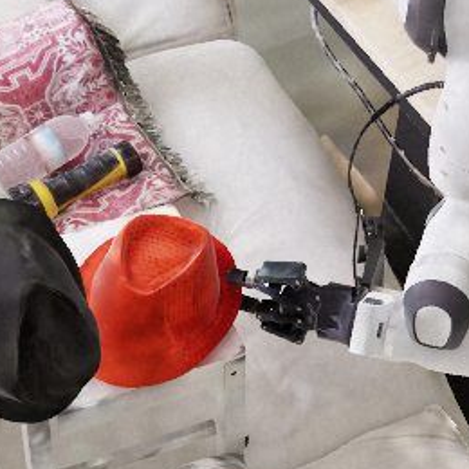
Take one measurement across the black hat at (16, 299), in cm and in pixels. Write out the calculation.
Actual size ≈ 26.8 cm
Endpoints: (16, 200), (16, 421)
Size in pixels = 421 − 200 = 221 px
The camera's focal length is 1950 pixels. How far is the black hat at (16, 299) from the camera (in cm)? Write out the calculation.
Depth = focal length × actual size ÷ size in pixels = 1950 × 26.8 ÷ 221 = 236.5 cm
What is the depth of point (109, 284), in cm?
238.9
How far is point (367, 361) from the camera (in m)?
2.712
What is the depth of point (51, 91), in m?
2.789
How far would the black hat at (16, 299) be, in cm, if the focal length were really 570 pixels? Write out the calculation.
Depth = focal length × actual size ÷ size in pixels = 570 × 26.8 ÷ 221 = 69.1 cm
